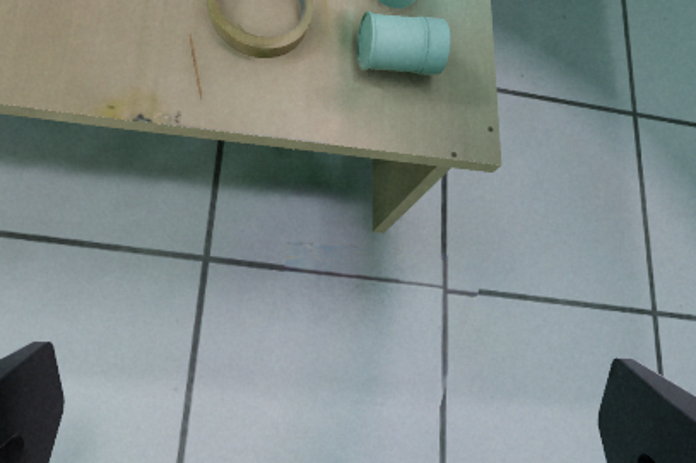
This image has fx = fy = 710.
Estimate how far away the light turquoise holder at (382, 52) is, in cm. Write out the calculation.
Physical size ≈ 8.1 cm
Edges: (357, 40), (449, 47)
Size in pixels = √((449 − 357)² + (47 − 40)²) = 92 px
Depth = focal length × physical size ÷ size in pixels = 710 × 8.1 ÷ 92 = 62.5 cm
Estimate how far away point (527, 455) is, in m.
0.825
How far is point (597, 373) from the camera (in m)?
0.878
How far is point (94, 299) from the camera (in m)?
0.778
